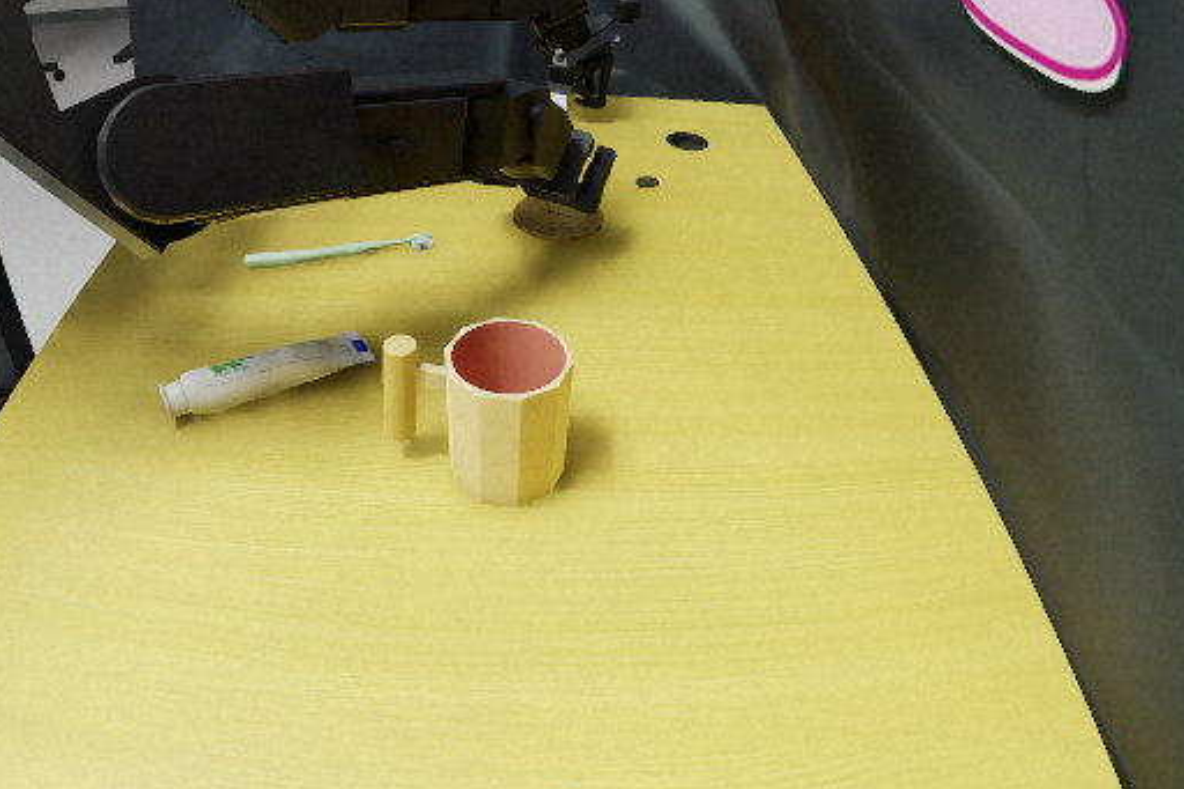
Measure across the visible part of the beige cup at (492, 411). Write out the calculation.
Physical span: about 12.6 cm
Opposite edges: (384, 411), (568, 411)
Apparent span = 568 - 384 = 184 px
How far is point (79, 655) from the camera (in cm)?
40.7
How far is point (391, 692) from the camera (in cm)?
42.5
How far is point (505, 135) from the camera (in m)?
0.630
